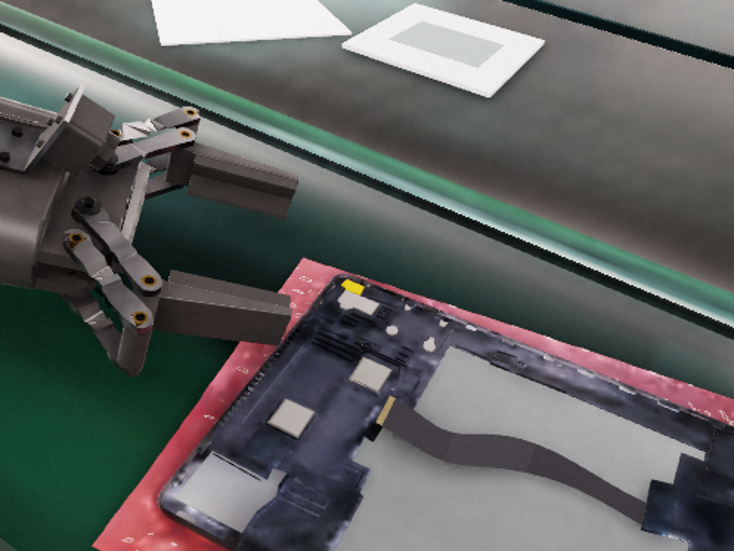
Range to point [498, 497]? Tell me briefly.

From the viewpoint of this photo, point [498, 497] is 311 mm away.

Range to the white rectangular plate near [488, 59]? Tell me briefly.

From the viewpoint of this photo, the white rectangular plate near [488, 59] is 626 mm away.

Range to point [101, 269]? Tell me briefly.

From the viewpoint of this photo, point [101, 269] is 289 mm away.

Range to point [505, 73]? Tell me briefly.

From the viewpoint of this photo, point [505, 73] is 609 mm away.

